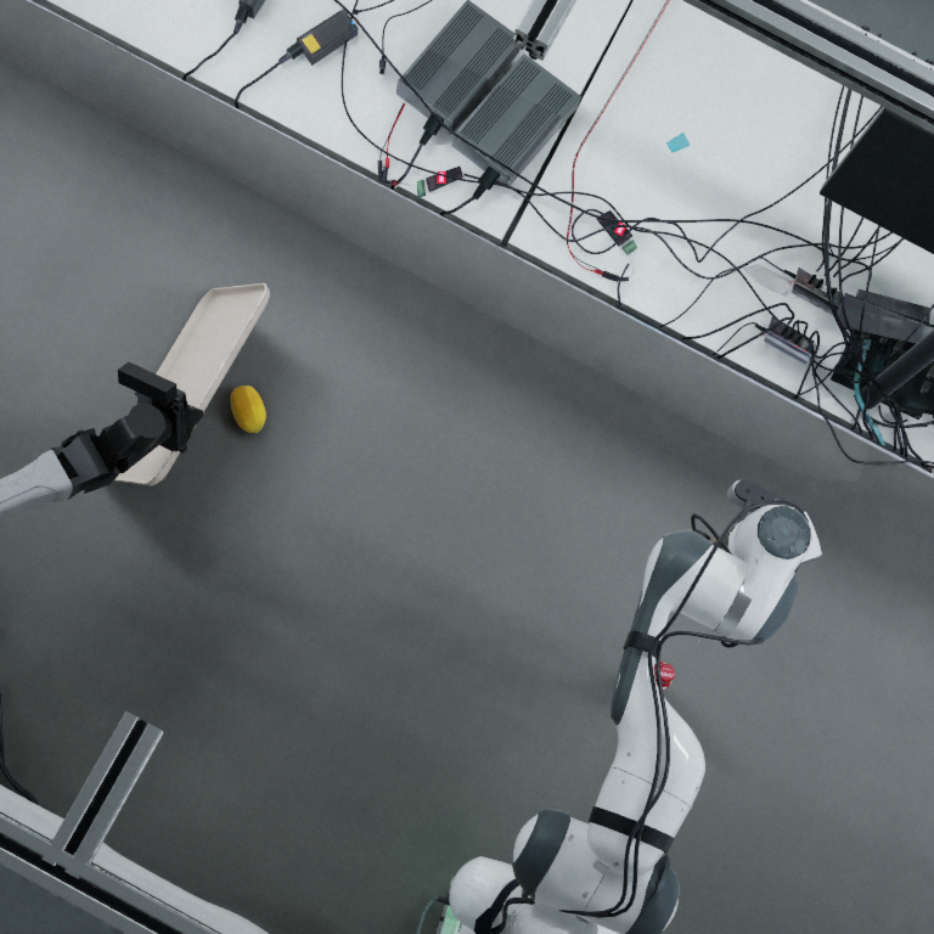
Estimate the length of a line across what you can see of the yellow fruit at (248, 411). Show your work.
Real span: about 8.1 cm
Edge pixels: (240, 386), (256, 432)
Apparent span = sqrt((256 - 240)^2 + (432 - 386)^2) = 49 px
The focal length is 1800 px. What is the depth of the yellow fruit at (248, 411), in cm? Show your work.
Distance from the camera = focal length * real span / apparent span = 1800 * 8.1 / 49 = 297.6 cm
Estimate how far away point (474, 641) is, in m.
3.002
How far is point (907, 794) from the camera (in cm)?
301.5
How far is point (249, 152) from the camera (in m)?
3.150
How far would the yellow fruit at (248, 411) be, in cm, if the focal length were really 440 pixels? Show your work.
Distance from the camera = focal length * real span / apparent span = 440 * 8.1 / 49 = 72.7 cm
